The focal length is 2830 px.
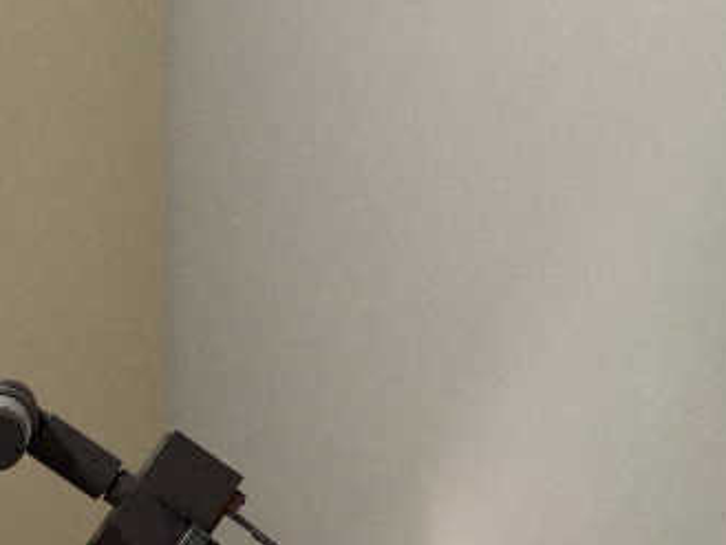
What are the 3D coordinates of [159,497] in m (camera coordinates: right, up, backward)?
(-0.196, -0.218, -2.738)

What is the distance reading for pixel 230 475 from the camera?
9.020ft

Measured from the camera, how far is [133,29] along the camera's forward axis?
4.202m

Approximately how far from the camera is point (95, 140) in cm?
418.8

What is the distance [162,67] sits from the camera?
4.217 m

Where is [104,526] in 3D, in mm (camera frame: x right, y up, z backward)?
(-250, -246, -2740)

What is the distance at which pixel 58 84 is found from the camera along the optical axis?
4169mm

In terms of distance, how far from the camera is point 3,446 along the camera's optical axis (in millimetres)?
2646

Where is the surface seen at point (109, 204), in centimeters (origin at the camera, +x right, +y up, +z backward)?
(-37.5, 10.1, -419.7)

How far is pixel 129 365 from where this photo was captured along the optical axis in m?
4.213

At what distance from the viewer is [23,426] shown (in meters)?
2.650

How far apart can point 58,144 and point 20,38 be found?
0.535 feet

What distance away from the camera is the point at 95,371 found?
13.771 ft

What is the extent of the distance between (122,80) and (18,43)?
6.43 inches
